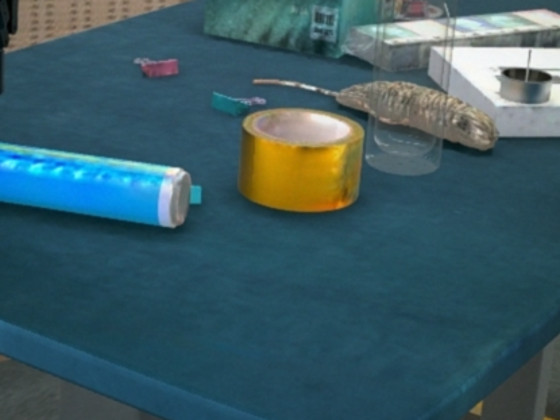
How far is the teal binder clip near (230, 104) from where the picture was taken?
I'd say 152 centimetres.
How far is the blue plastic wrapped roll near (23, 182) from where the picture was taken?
I'd say 124 centimetres.
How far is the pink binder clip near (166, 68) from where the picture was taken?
I'd say 163 centimetres.
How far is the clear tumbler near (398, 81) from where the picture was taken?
I'd say 136 centimetres.
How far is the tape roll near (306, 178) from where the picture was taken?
I'd say 128 centimetres.
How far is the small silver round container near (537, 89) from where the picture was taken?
I'd say 151 centimetres.
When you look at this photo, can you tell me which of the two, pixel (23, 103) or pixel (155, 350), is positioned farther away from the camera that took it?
Pixel (23, 103) lies farther out.
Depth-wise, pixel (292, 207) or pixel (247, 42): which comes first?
Pixel (292, 207), by the look of it.
